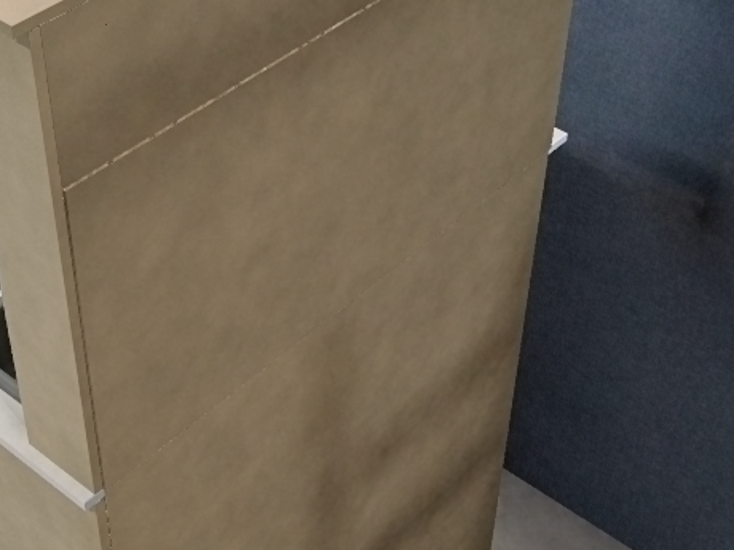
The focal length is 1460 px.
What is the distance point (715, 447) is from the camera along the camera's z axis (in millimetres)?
1782

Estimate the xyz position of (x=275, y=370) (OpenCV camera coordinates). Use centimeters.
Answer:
(-7.9, 8.3, 126.2)

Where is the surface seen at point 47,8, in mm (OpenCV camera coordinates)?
(-189, -157, 858)

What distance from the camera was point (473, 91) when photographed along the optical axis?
130.8 centimetres

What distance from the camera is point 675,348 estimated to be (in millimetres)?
1753

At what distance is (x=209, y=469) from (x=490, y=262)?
1.333 feet

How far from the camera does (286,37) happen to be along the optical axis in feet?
3.47

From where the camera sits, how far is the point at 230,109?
1.04 m

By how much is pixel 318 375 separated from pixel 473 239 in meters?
0.23

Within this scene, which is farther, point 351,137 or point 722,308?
point 722,308

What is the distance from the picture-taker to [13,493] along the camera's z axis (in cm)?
125.0

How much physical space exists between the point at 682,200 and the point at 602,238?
131mm

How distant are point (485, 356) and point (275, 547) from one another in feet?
1.11

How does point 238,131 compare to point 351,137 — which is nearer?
point 238,131

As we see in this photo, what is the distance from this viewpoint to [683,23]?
1.55 metres

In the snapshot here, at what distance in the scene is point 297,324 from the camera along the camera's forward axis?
125.5 cm

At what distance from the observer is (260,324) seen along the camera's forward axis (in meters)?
1.21

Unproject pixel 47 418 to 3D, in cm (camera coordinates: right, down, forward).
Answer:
(-24.8, 11.1, 112.3)

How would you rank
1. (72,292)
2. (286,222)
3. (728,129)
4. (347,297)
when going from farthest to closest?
1. (728,129)
2. (347,297)
3. (286,222)
4. (72,292)

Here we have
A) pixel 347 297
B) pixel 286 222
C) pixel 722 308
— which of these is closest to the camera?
pixel 286 222

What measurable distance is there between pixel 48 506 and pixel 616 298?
819mm

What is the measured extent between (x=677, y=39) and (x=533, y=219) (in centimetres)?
24.4

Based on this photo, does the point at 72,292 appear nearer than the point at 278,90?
Yes
